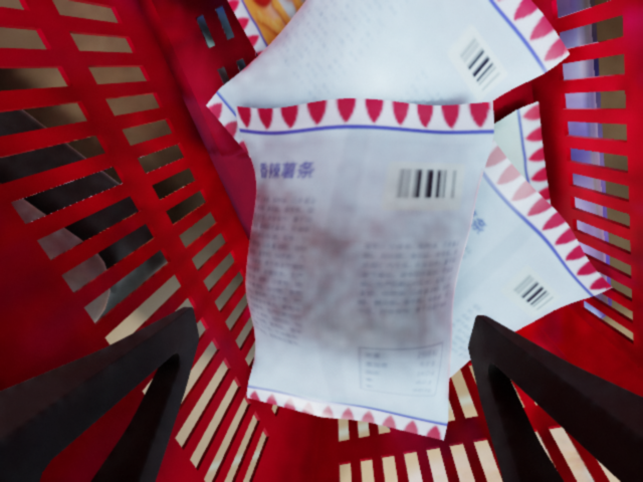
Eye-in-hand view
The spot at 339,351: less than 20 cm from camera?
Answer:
yes
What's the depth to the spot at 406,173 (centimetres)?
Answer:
roughly 13.8 cm
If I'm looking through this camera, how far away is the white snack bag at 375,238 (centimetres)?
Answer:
roughly 13.5 cm
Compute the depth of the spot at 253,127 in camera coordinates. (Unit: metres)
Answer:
roughly 0.153 m
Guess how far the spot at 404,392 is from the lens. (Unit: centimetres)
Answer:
roughly 15.5 cm
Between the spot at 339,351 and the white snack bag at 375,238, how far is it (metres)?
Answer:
roughly 0.049 m
